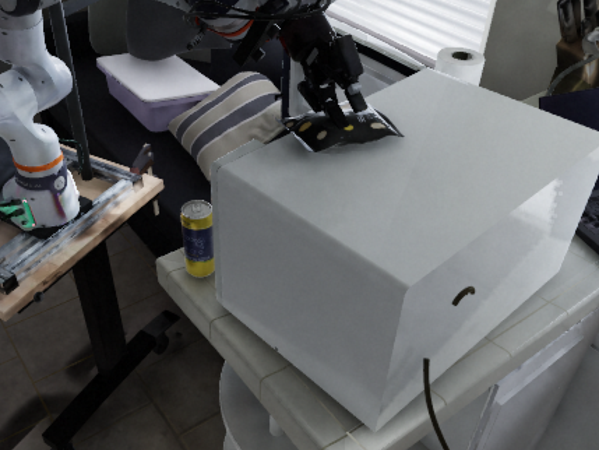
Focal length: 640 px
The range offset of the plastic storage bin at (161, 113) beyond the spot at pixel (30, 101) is 1.15 m.
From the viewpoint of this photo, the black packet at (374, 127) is 1.00 m away.
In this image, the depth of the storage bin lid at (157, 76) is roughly 2.58 m.
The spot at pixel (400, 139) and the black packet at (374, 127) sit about 0.06 m from each other.
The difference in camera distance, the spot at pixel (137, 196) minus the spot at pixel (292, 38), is 0.79 m.
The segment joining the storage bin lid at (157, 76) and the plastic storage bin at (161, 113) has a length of 0.20 m.
